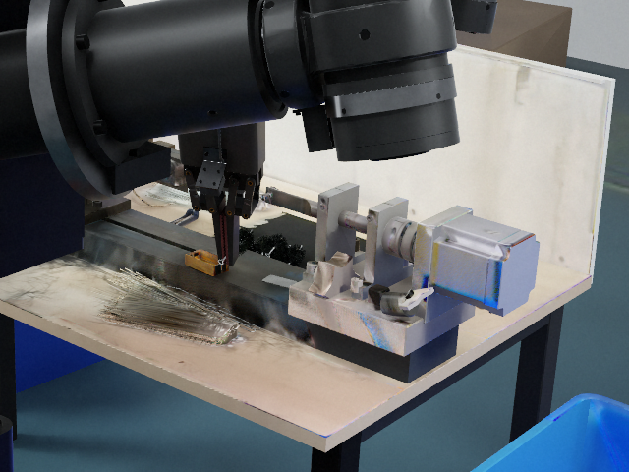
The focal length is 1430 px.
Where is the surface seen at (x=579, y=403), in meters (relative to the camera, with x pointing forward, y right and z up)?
(1.790, 0.332, -0.210)

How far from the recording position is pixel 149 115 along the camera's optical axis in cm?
96.4

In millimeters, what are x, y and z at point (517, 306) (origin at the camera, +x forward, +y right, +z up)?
(1552, 221, -76)

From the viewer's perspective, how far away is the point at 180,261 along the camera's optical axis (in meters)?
1.791

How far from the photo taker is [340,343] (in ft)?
5.409

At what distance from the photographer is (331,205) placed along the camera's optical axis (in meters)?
1.638

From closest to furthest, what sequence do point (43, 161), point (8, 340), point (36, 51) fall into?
point (36, 51) < point (43, 161) < point (8, 340)

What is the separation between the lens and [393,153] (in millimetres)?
921

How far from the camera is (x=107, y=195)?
3.253ft

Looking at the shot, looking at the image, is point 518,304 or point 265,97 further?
point 518,304

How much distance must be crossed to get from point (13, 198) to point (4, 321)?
1632 millimetres

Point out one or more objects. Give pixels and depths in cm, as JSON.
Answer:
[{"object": "metal machine", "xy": [396, 333], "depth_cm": 156.2}, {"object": "small yellow trough", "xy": [211, 267], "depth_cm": 174.6}]

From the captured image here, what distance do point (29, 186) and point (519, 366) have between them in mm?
1032

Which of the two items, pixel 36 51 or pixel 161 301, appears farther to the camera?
pixel 161 301

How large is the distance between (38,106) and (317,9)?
0.632 feet

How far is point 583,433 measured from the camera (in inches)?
71.59

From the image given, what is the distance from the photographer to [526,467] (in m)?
1.710

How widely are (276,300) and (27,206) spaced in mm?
630
